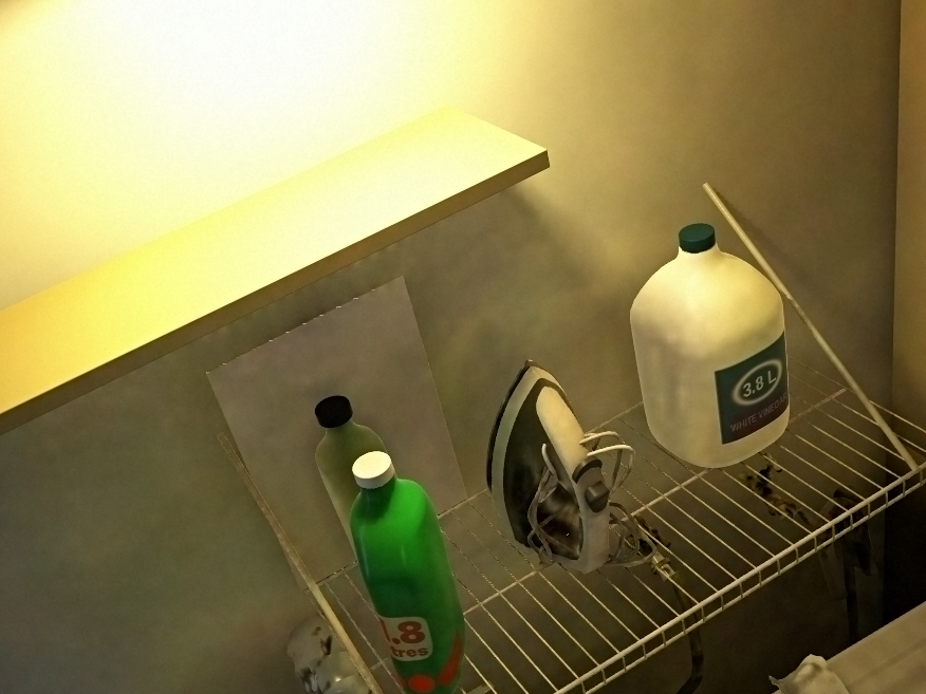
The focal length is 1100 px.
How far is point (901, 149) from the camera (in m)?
1.431
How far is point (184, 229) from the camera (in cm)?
103.7
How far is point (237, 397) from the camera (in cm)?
115.0
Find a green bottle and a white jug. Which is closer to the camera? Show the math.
Green bottle: at (400, 521), depth ≈ 100.9 cm
White jug: at (698, 308), depth ≈ 118.5 cm
Depths: 100.9 < 118.5
Closer: green bottle
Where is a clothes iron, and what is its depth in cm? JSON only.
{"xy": [532, 493], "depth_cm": 118.2}
